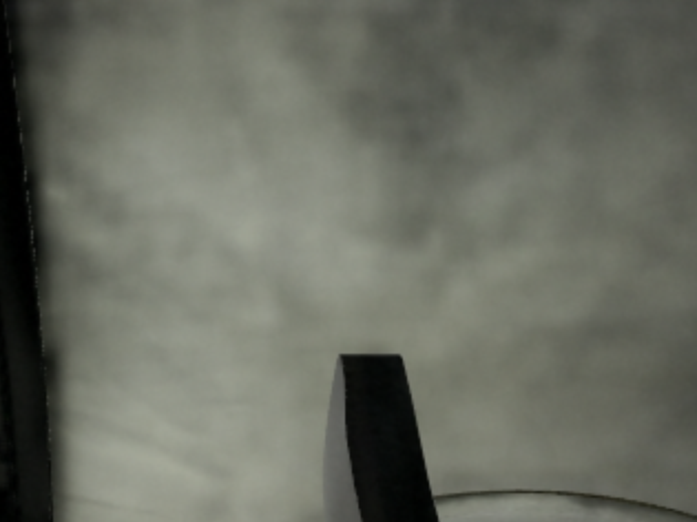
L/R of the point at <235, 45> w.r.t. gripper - right
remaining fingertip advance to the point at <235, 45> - 1 inch
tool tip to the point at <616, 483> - 3 inches
